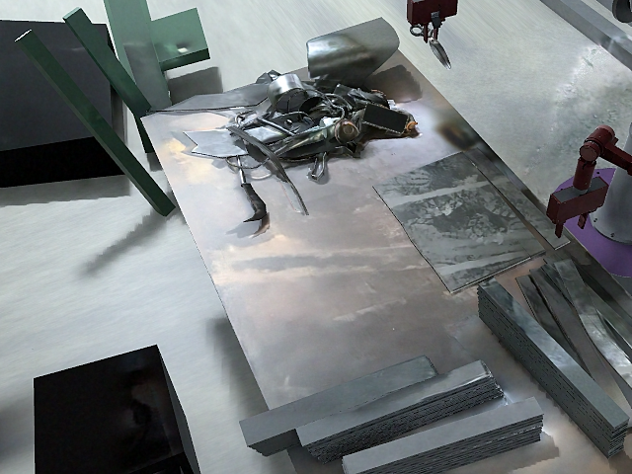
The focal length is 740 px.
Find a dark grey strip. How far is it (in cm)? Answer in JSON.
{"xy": [581, 341], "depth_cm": 195.0}
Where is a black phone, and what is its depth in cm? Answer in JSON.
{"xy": [392, 122], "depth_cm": 256.3}
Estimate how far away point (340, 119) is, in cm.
253.1
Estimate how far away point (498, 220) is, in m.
2.263
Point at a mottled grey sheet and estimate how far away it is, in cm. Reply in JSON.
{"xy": [488, 245], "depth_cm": 219.9}
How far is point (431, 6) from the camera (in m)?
2.395
